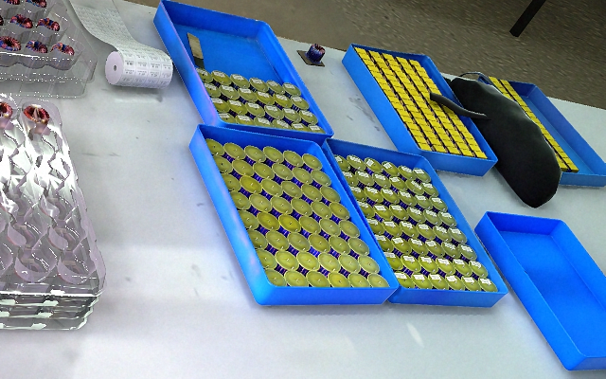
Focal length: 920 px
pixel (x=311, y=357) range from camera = 1.15 metres.
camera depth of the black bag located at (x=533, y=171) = 1.74 metres.
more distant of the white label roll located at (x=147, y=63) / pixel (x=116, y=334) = The white label roll located at (x=147, y=63).
